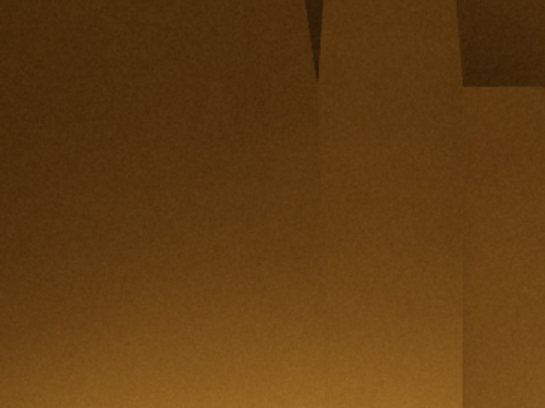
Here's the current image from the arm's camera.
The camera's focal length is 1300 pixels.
Operator: Give me the range from the camera to the spot at <74, 319>.
Options: 92 millimetres | 20 millimetres | 43 millimetres | 9 millimetres
Robot: 92 millimetres
Operator: From the camera, how far is the spot at <473, 172>?
Options: 52 millimetres | 90 millimetres
Robot: 90 millimetres
Operator: How far into the scene is the spot at <268, 287>, counting from the camera?
Options: 92 millimetres | 255 millimetres | 154 millimetres
Robot: 92 millimetres
Operator: What's the camera's distance to the spot at <316, 371>?
Options: 365 millimetres | 185 millimetres | 94 millimetres
Robot: 94 millimetres
Operator: depth from camera for the spot at <114, 402>
Options: 93 millimetres | 55 millimetres
Robot: 93 millimetres
